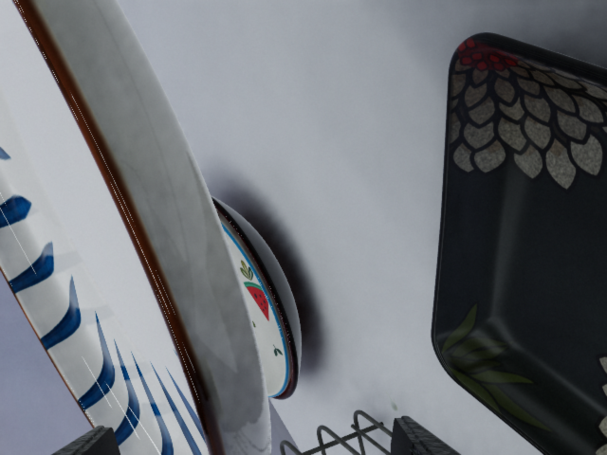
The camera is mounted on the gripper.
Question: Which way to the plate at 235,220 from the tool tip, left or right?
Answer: left

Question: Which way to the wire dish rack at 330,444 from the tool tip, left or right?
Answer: right

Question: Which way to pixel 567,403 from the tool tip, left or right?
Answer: right

